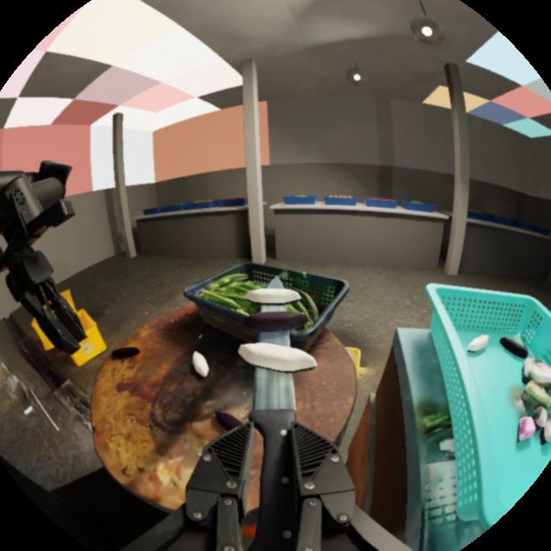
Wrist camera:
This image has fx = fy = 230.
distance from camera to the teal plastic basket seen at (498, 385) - 20.5 centimeters
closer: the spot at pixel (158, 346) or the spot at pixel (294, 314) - the spot at pixel (294, 314)
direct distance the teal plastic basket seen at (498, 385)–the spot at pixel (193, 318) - 68.8 centimeters
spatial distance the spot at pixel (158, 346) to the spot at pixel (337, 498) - 51.3 centimeters
